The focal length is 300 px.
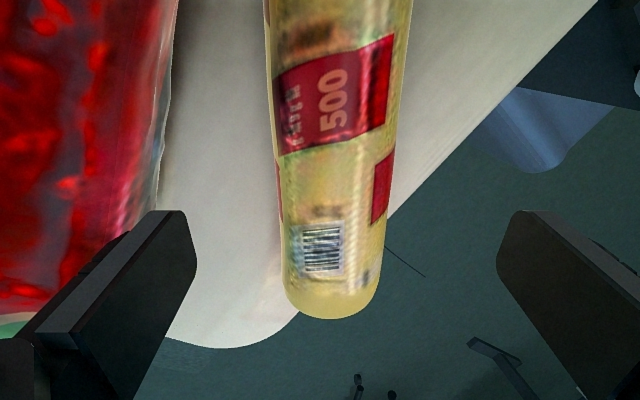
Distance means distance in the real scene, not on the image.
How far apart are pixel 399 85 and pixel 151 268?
0.106 m

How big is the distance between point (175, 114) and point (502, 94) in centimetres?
19.0

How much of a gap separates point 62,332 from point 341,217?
0.102 m

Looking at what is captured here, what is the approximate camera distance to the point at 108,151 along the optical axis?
94 millimetres

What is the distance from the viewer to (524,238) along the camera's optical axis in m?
0.073

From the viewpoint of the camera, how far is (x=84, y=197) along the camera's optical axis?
3.85 inches

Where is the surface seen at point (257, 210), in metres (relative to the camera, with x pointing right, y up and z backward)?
(-0.039, -0.007, -0.185)

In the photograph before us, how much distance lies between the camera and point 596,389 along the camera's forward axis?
0.054 metres

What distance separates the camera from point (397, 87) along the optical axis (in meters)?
0.117

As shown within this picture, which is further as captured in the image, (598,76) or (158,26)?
(598,76)

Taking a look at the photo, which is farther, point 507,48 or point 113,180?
point 507,48

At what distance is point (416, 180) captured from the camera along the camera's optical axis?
201mm

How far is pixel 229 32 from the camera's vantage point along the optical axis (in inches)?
5.40

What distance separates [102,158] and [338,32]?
0.086 m

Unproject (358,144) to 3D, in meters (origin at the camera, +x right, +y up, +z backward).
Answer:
(0.015, 0.022, -0.117)

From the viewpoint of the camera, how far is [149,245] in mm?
61

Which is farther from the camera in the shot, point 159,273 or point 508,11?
point 508,11
